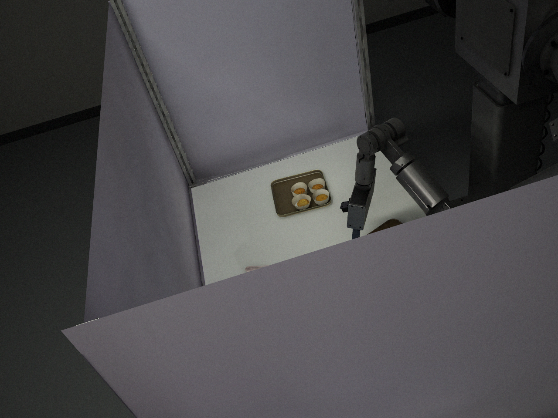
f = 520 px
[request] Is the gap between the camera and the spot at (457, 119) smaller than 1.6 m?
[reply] No
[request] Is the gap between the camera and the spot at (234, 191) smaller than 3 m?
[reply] Yes
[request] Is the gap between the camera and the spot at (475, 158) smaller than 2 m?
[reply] Yes
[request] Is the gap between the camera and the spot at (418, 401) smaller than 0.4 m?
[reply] No
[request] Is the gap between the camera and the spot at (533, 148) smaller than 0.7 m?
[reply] No
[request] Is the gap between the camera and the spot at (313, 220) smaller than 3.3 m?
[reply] Yes
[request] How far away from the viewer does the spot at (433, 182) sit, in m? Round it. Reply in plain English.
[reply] The depth is 1.2 m.
